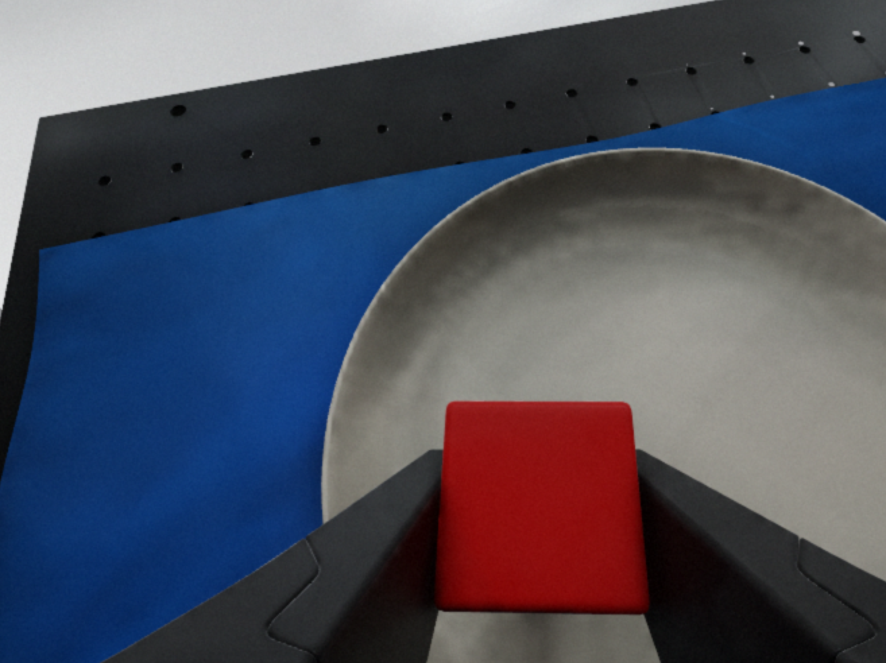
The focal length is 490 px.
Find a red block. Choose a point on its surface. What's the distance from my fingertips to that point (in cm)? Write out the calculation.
Where the fingertips would meet: at (523, 478), depth ≈ 8.9 cm
Red block: at (515, 488), depth ≈ 7.1 cm
Ahead = object depth - fingertip depth = 7.1 - 8.9 = -1.8 cm
Right of the fingertips ≈ -0.2 cm
Down from the fingertips ≈ -0.4 cm
Total distance = sqrt(ahead^2 + right^2 + down^2) = sqrt((-1.8)^2 + (-0.2)^2 + (-0.4)^2) = 1.9 cm
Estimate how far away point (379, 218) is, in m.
0.193
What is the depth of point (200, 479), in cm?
15.3
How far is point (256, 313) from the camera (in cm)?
17.7
